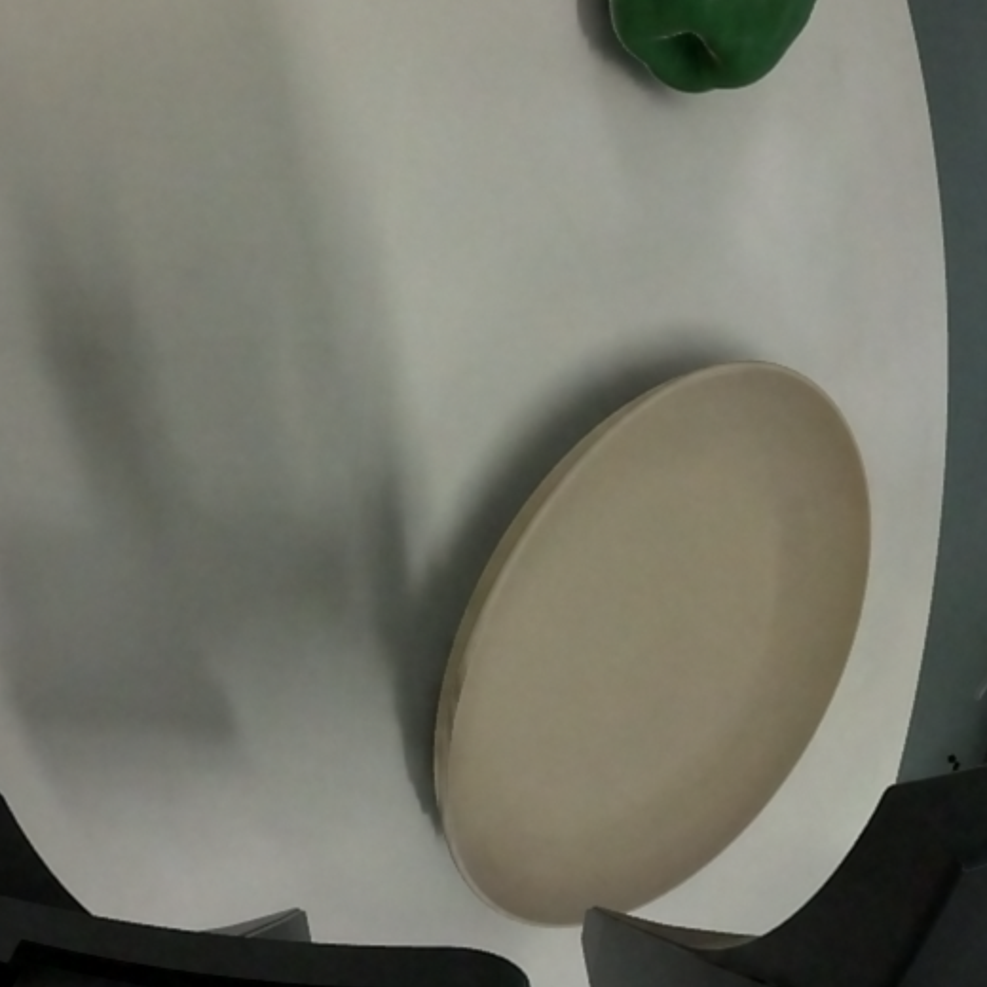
What's the depth to the green bell pepper, in centimeters?
Answer: 14.4 cm.
What's the fingertip-to-target distance if the target is the beige plate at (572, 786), in centimeters?
Answer: 12.7 cm.
I want to know how far the spot at (317, 192) is from the camera. Measure in centimeters.
Answer: 16.0 cm.
distance from fingertips to the spot at (773, 608), in centimeters?
Answer: 21.9 cm.
For a student exercise: find the displacement, in the gripper frame, from the fingertips to the spot at (200, 636). Measure in centimeters.
Answer: Left: 6.3 cm, up: 4.5 cm and forward: 5.2 cm.
